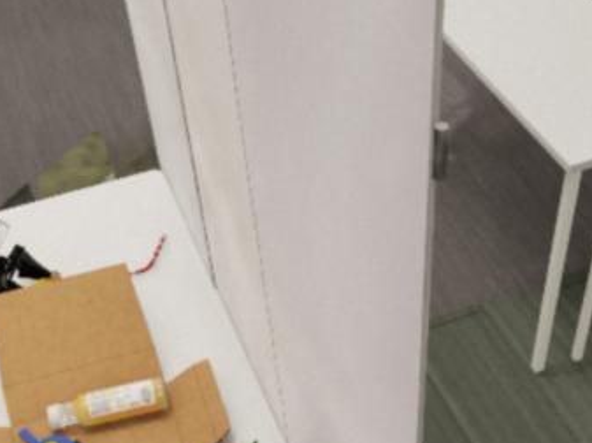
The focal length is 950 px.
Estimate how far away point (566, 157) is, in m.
2.000
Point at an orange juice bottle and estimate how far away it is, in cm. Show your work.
Pixel: (99, 403)
Edge pixels: (60, 415), (164, 392)
Size in pixels = sqrt((164 - 60)^2 + (415 - 392)^2) = 107 px
True size ≈ 17.0 cm
Distance from the camera = focal length * true size / size in pixels = 950 * 17.0 / 107 = 150.9 cm
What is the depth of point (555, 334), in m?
2.666
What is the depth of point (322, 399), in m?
1.144
